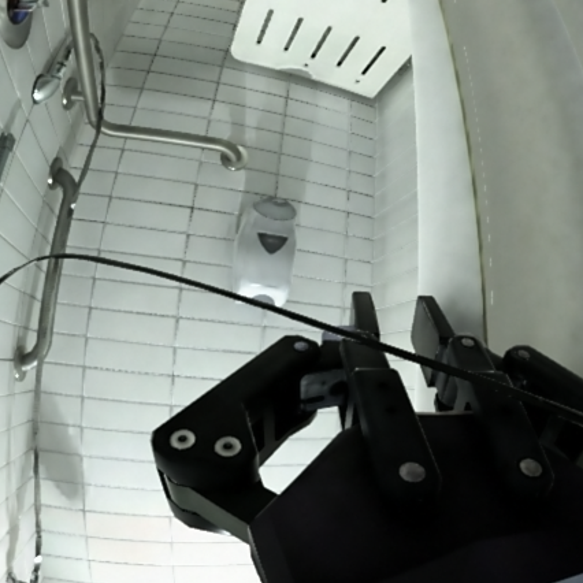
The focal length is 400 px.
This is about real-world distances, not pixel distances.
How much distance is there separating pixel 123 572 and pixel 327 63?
160.7cm

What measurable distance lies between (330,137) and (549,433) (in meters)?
1.254

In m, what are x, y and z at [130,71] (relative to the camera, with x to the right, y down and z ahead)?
(-0.516, -0.686, 1.056)

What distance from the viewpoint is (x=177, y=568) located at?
2.791ft

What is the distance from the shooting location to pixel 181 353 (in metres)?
0.973

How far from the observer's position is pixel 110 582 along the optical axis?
0.786 m

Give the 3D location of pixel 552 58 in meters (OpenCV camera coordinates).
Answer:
(0.133, -0.126, 0.152)

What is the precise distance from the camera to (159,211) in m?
1.019

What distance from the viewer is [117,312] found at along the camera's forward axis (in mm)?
941

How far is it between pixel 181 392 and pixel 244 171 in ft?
2.068

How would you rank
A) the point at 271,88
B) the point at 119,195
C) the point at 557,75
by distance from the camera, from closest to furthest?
the point at 557,75, the point at 119,195, the point at 271,88

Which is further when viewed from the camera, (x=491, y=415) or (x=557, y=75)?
(x=557, y=75)

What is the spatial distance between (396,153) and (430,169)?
103.4cm

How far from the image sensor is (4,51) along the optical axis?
436 millimetres

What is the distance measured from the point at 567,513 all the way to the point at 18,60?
2.668ft

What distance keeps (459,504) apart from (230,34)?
4.872 ft

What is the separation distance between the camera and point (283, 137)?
3.851 feet

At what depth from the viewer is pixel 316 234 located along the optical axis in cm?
114.8

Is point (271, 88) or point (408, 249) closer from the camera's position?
point (408, 249)

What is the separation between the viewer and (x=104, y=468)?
856 mm

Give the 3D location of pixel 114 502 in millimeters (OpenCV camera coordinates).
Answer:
(-462, 523, 844)

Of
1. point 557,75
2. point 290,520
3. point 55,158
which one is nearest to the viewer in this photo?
point 290,520

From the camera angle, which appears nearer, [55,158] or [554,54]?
[554,54]
